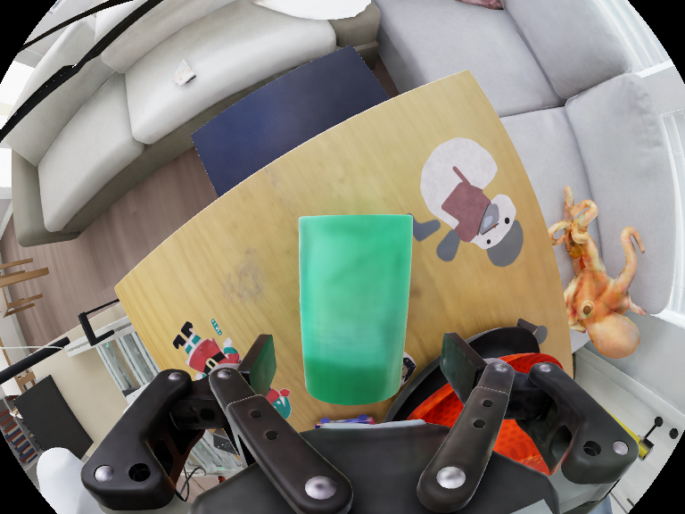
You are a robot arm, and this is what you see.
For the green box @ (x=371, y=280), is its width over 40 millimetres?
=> Yes.
